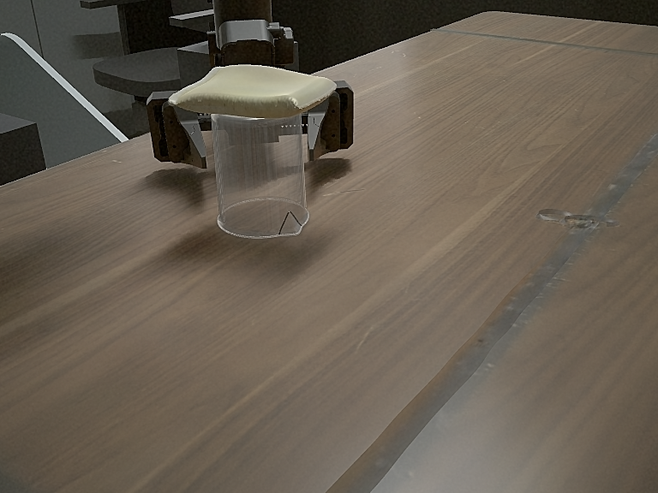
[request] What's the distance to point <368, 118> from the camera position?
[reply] Point <368, 118> sits about 819 millimetres away.
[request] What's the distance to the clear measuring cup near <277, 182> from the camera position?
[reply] The clear measuring cup near <277, 182> sits about 543 millimetres away.
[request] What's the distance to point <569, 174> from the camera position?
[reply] Point <569, 174> sits about 660 millimetres away.
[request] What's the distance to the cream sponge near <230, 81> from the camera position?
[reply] The cream sponge near <230, 81> sits about 547 millimetres away.
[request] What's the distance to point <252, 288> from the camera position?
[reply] Point <252, 288> sits about 493 millimetres away.
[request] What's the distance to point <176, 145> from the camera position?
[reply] Point <176, 145> sits about 654 millimetres away.
